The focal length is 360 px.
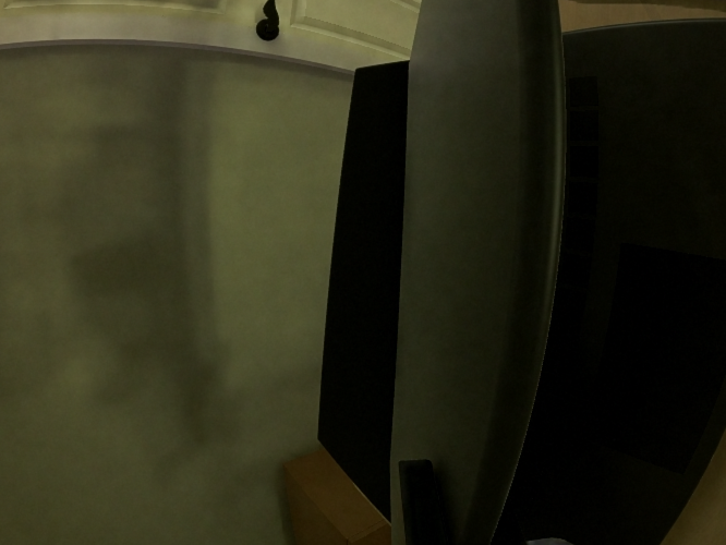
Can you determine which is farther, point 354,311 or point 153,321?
point 153,321

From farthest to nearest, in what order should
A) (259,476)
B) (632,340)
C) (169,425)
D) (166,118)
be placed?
(259,476) > (169,425) > (166,118) > (632,340)

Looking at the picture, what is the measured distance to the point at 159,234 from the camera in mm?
887

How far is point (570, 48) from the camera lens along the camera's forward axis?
0.477 feet

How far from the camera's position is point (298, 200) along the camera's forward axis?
3.669ft

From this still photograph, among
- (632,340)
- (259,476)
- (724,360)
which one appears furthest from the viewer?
(259,476)

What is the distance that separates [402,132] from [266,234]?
0.862 m

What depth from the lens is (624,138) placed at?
0.134m

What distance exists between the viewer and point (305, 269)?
1187 mm

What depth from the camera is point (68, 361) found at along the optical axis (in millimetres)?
772

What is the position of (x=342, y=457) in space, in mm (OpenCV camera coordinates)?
(-28, 239, 431)

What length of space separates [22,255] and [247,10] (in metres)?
0.873

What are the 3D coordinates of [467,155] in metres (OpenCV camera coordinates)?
(0.019, -0.021, 0.061)

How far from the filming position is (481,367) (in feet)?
0.160

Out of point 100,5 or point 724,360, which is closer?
point 724,360

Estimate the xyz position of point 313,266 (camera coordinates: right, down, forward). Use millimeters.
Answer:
(-164, -19, 1202)

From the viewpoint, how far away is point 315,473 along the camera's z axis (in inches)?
47.52

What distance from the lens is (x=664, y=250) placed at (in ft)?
0.412

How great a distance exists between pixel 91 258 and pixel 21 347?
1.130 ft

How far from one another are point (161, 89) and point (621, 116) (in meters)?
1.028

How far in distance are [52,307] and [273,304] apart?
68.4 centimetres

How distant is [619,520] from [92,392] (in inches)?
46.57

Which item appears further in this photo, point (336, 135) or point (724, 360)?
point (336, 135)
